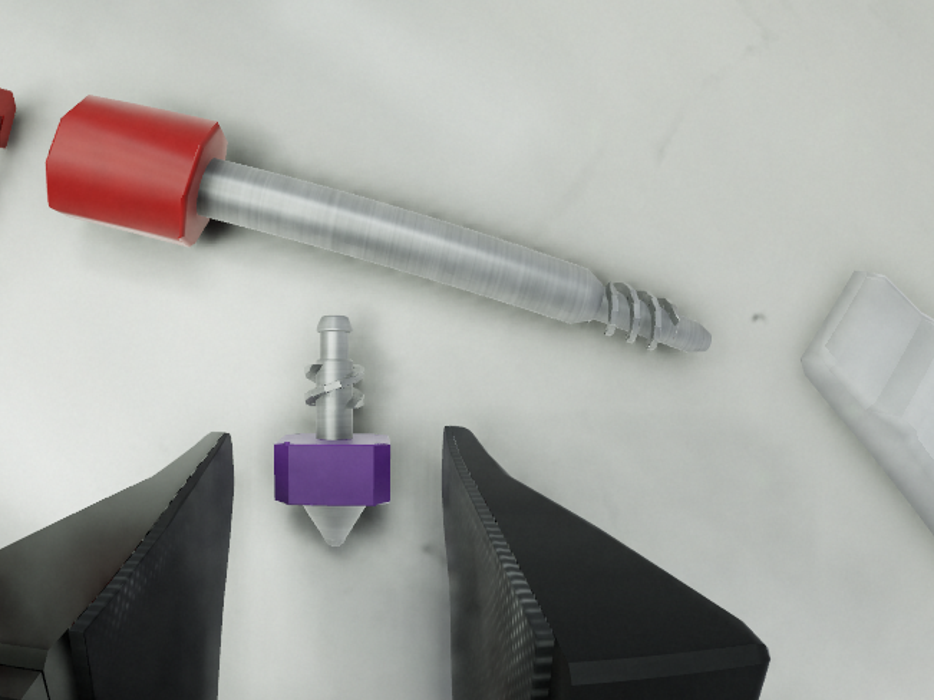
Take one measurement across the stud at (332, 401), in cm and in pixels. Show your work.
Real size ≈ 4.3 cm
Edges: (332, 315), (332, 546)
Size in the image = 546 - 315 = 231 px
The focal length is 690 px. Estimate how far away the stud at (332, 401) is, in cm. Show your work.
Distance from the camera = focal length * real size / size in the image = 690 * 4.3 / 231 = 12.8 cm
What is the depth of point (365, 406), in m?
0.14
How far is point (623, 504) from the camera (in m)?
0.14
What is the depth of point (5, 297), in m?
0.14
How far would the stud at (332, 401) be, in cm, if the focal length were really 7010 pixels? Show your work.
Distance from the camera = focal length * real size / size in the image = 7010 * 4.3 / 231 = 130.5 cm
